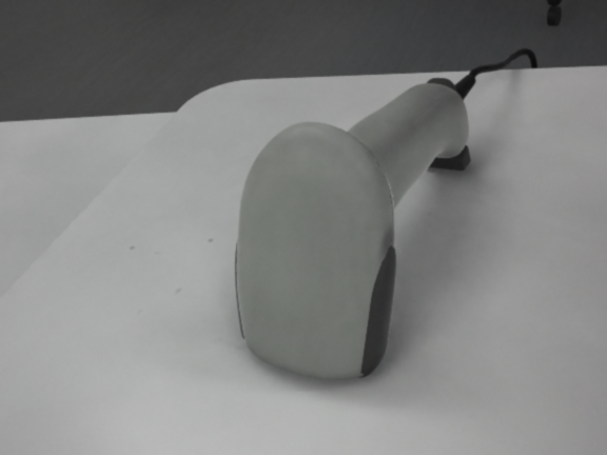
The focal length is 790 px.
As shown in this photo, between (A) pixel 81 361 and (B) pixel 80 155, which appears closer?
(A) pixel 81 361

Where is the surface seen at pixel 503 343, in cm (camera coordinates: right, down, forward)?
(7.7, 4.5, 30.6)

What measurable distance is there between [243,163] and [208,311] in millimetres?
131

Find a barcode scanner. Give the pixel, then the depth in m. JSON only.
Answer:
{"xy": [314, 198], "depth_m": 0.290}

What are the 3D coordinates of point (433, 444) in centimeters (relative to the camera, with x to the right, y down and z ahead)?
(4.5, 7.5, 27.4)

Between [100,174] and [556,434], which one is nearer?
[556,434]

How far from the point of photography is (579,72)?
1.543 ft

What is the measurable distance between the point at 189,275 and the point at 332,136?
0.129 meters

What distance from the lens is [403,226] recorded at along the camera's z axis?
381 mm

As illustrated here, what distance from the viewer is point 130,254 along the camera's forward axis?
1.351 feet

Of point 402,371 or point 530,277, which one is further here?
point 530,277

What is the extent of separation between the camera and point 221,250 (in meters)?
0.397

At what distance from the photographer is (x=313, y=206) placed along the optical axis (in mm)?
290

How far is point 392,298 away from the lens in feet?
0.987

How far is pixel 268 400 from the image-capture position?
30.7cm

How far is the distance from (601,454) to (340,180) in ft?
0.411

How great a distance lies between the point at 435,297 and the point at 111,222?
0.199 metres

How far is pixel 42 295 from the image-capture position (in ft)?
1.305
